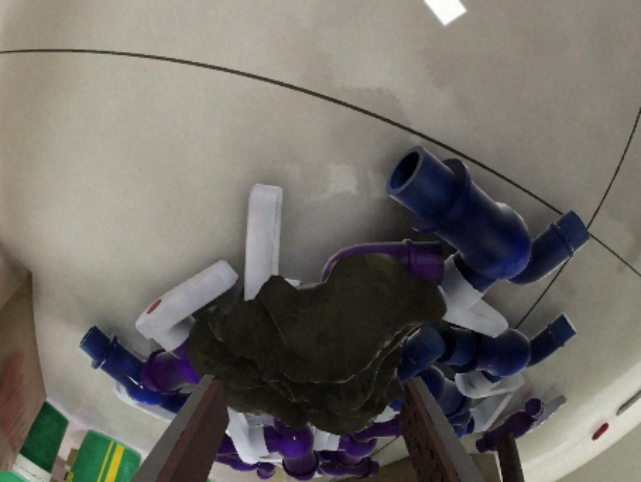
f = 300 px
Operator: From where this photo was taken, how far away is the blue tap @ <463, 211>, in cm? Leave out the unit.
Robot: 8.2
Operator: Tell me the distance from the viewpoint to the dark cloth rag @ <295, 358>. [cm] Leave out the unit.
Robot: 8.6
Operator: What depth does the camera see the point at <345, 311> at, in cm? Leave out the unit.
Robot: 8.4
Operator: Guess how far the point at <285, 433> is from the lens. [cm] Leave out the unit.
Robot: 15.1
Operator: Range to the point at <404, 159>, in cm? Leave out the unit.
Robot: 9.2
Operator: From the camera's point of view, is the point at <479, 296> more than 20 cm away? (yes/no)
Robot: No.
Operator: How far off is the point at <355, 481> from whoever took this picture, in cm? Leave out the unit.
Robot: 28.2
